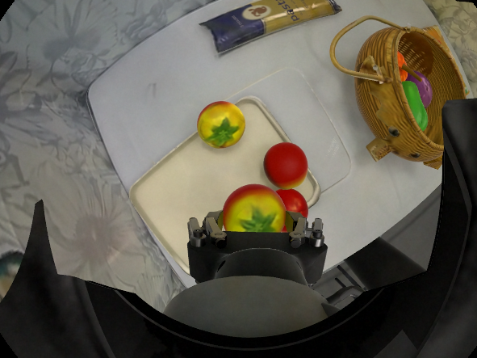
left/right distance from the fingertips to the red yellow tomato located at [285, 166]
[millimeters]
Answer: Measured left/right from the fingertips, the red yellow tomato located at [285, 166] sits 43 millimetres to the right.
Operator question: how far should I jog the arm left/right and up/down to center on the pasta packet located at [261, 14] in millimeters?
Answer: Centering the claw on the pasta packet located at [261, 14] means moving it 19 millimetres to the right and 333 millimetres up.
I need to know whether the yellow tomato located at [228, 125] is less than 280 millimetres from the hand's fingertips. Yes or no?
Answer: yes
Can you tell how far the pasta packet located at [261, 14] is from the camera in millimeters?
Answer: From where the picture was taken, the pasta packet located at [261, 14] is about 281 millimetres away.
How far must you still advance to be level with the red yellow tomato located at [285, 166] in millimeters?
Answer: Counting only the direction the gripper points, the red yellow tomato located at [285, 166] is ahead of the jaw tips by 34 millimetres.
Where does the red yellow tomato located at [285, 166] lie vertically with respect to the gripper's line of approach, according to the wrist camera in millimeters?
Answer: In the eye-in-hand camera, the up/down gap between the gripper's aim and the red yellow tomato located at [285, 166] is 52 millimetres up.
